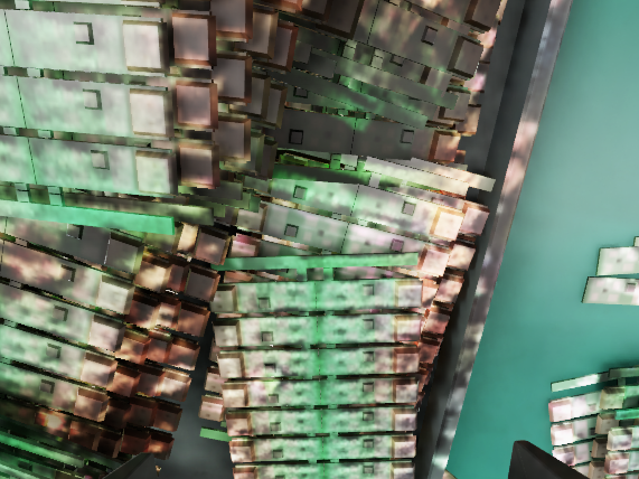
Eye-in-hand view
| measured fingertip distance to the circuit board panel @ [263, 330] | 5.0 cm |
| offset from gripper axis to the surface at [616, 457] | right 10.8 cm, then down 4.5 cm |
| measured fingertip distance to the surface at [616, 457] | 12.7 cm |
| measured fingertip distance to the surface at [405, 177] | 8.0 cm |
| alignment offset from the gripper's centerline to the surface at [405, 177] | right 2.1 cm, then up 6.2 cm |
